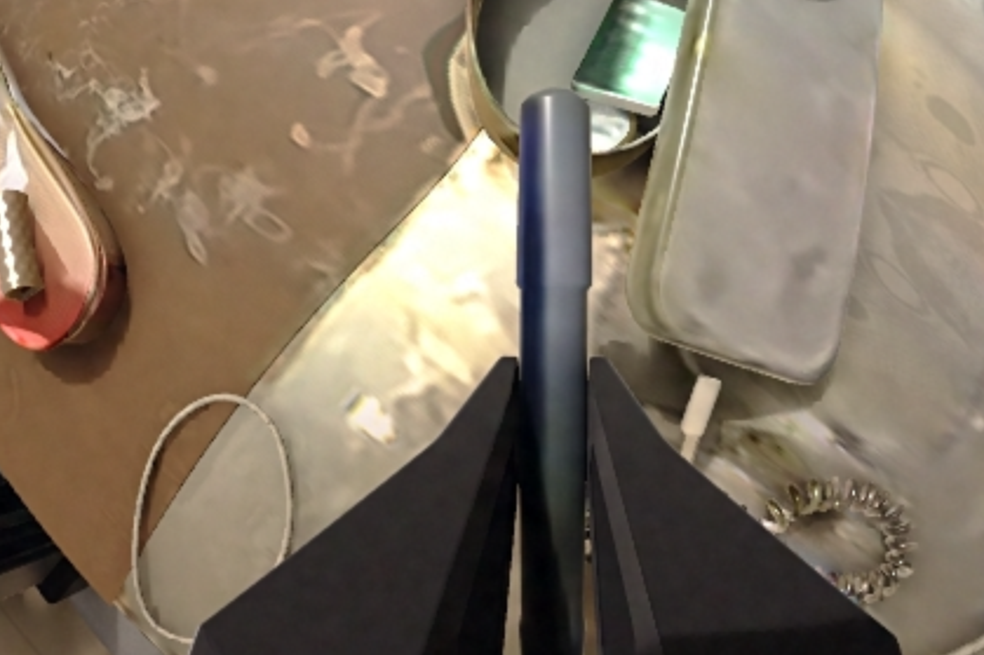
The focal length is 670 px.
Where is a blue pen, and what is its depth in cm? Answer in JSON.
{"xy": [543, 501], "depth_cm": 10.5}
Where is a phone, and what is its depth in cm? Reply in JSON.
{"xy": [740, 273], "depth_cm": 15.8}
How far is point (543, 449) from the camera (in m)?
0.106
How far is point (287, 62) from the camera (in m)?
0.198
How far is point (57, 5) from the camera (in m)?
0.203
